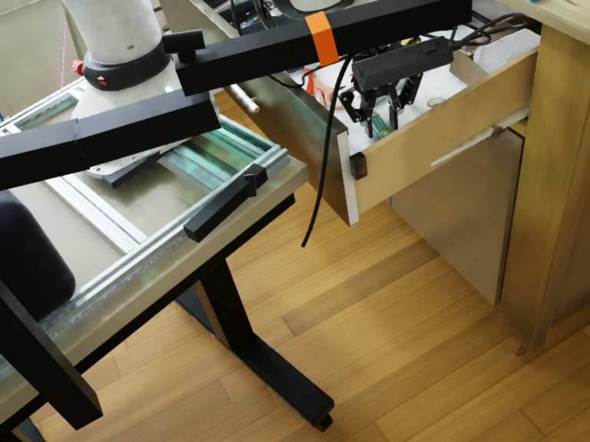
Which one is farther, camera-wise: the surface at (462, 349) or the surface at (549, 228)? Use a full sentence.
Between the surface at (549, 228) and the surface at (462, 349), the one that lies farther from the camera is the surface at (462, 349).
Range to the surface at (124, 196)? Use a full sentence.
The surface at (124, 196) lies at roughly 919 mm from the camera.
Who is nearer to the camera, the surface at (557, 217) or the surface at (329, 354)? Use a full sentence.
Between the surface at (557, 217) and the surface at (329, 354), the one that comes first in depth is the surface at (557, 217).
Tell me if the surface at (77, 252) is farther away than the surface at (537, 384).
No.
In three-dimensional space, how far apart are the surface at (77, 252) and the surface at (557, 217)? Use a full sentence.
As the crow flies, the surface at (77, 252) to the surface at (557, 217) is 783 mm.
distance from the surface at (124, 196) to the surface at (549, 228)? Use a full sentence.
Measured point to point, the surface at (124, 196) and the surface at (549, 228) are 731 mm apart.
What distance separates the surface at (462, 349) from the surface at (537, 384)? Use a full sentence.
The Euclidean distance from the surface at (462, 349) to the surface at (537, 384) measures 180 mm.
